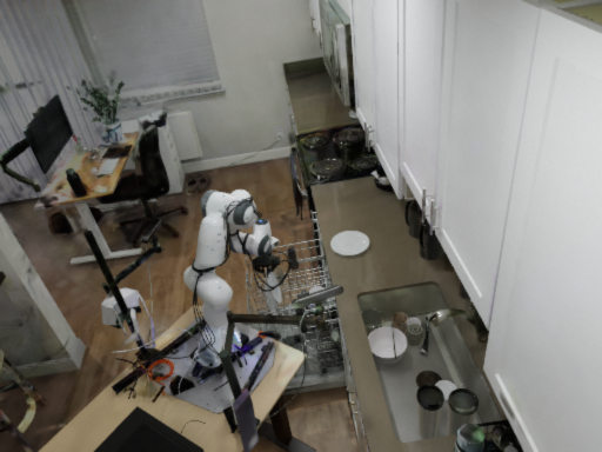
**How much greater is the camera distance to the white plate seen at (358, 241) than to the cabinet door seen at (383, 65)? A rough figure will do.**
2 feet more distance.

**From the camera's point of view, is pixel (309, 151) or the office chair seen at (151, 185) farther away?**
I'd go with the office chair seen at (151, 185).

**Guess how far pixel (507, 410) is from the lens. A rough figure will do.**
The depth is 4 feet.

